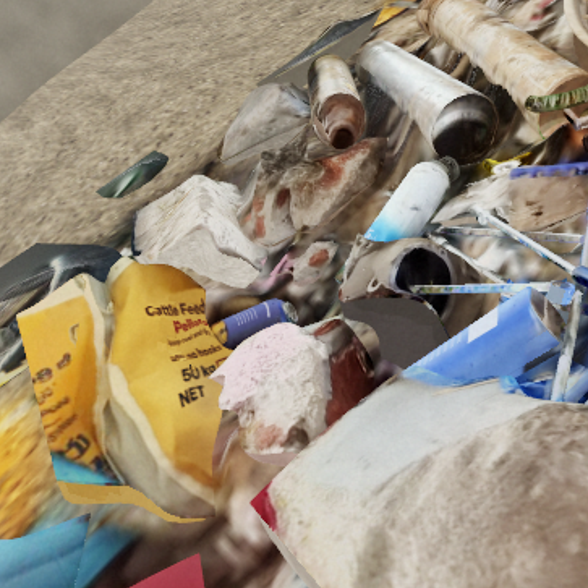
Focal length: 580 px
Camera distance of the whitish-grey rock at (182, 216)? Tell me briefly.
Roughly 859 mm from the viewpoint.

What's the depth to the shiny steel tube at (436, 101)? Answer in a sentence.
That's 768 mm.

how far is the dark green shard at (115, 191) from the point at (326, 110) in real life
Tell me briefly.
Just about 483 mm.

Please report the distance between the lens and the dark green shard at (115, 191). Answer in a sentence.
It's about 1151 mm away.

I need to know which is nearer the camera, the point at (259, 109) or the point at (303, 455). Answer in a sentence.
The point at (303, 455) is nearer the lens.

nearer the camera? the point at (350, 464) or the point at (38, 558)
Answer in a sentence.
The point at (350, 464) is nearer the lens.

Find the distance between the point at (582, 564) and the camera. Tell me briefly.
Maybe 299 mm.

